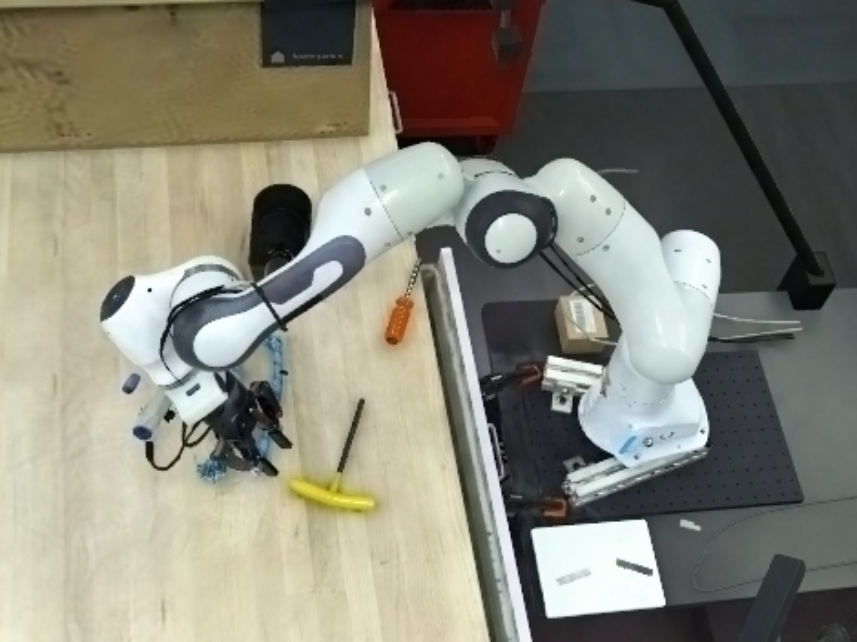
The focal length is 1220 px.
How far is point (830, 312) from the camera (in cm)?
235.7
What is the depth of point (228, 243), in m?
2.049
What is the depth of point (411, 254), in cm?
209.8
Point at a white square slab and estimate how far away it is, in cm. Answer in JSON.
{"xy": [619, 569], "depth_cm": 197.2}
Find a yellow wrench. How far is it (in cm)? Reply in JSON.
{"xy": [363, 506], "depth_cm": 180.8}
